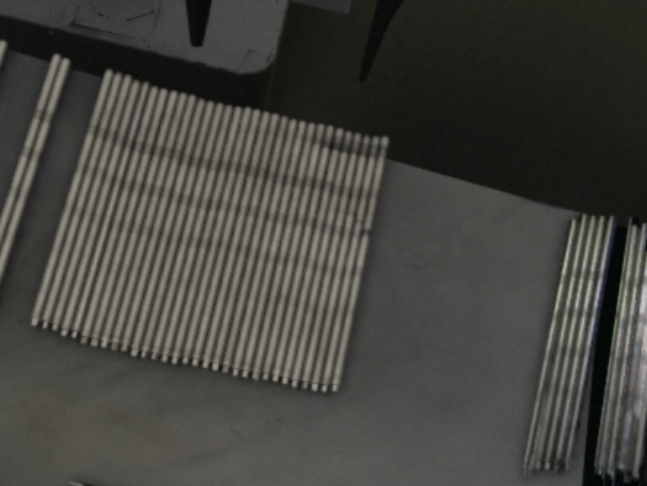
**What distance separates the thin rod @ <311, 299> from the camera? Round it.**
65 cm

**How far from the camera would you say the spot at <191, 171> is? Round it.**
67 cm

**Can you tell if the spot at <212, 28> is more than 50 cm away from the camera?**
yes

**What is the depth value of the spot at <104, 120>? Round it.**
67 cm

